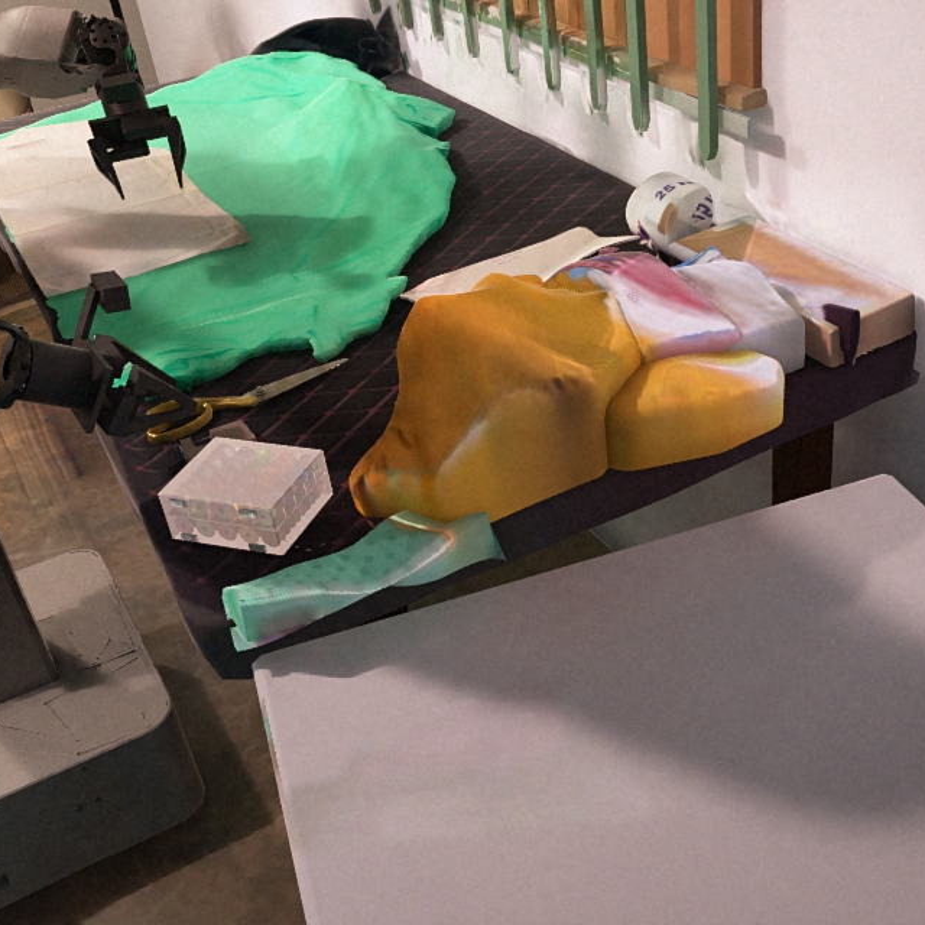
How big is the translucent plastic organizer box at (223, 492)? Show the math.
True span: about 14.2 cm
Edges: (166, 485), (323, 505)
Span in pixels = sqrt((323 - 166)^2 + (505 - 485)^2) = 158 px
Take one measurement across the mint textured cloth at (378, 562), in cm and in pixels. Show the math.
True span: about 24.2 cm
Edges: (227, 614), (489, 524)
Span in pixels = sqrt((489 - 227)^2 + (614 - 524)^2) = 277 px
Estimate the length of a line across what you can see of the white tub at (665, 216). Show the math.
True span: about 10.9 cm
Edges: (631, 232), (705, 186)
Span in pixels = sqrt((705 - 631)^2 + (232 - 186)^2) = 87 px
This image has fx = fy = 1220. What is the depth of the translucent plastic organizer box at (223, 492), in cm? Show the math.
Depth = focal length * true span / span in pixels = 1220 * 14.2 / 158 = 109.6 cm
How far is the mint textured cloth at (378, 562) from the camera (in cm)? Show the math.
Depth = focal length * true span / span in pixels = 1220 * 24.2 / 277 = 106.6 cm
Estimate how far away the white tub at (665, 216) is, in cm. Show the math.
Depth = focal length * true span / span in pixels = 1220 * 10.9 / 87 = 152.9 cm
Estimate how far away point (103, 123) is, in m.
1.583
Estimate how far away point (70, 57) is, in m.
1.663
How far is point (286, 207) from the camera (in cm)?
180.5
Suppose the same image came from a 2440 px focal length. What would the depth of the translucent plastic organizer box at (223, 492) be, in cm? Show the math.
Depth = focal length * true span / span in pixels = 2440 * 14.2 / 158 = 219.3 cm
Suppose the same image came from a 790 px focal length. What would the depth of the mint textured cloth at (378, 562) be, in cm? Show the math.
Depth = focal length * true span / span in pixels = 790 * 24.2 / 277 = 69.0 cm
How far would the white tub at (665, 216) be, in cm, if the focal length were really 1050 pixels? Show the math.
Depth = focal length * true span / span in pixels = 1050 * 10.9 / 87 = 131.6 cm
